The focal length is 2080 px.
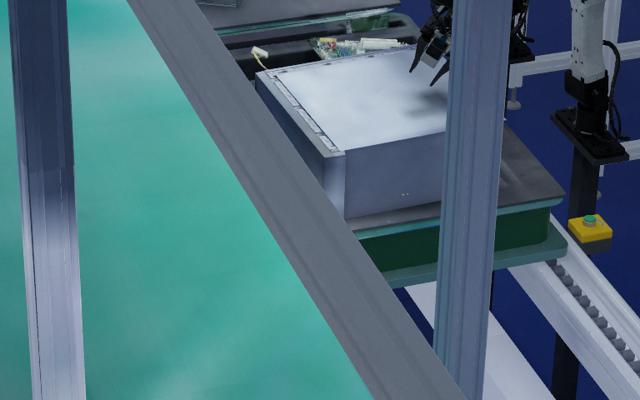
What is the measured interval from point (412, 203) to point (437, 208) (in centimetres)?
5.0

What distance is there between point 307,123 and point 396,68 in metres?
0.297

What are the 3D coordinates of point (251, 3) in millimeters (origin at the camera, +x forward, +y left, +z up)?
(4852, 160, 458)

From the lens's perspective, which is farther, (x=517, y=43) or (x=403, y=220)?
(x=517, y=43)

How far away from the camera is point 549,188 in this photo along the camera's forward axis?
4168mm

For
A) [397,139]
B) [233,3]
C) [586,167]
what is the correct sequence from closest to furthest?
1. [397,139]
2. [586,167]
3. [233,3]

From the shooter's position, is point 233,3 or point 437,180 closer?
point 437,180

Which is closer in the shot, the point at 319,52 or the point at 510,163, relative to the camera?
the point at 510,163

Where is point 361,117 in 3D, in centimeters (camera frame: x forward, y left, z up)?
(407.0, -8.1, 16.1)

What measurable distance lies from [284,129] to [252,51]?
16.72 inches

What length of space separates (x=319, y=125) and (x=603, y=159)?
2.013ft

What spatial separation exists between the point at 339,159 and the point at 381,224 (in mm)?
177

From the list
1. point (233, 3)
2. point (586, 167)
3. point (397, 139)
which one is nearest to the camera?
point (397, 139)

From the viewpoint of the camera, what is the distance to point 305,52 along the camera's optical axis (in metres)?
4.678

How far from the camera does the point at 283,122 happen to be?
161.99 inches

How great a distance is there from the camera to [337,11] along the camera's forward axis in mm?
4833

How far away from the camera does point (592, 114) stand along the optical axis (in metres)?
4.264

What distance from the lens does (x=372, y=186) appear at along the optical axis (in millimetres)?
4033

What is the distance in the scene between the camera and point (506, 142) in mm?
4322

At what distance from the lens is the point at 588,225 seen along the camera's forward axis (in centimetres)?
421.6

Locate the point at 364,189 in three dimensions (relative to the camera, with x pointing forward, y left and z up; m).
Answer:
(4.029, -0.086, 0.020)

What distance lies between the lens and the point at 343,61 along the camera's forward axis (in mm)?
4278

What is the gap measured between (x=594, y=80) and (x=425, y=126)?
398 mm
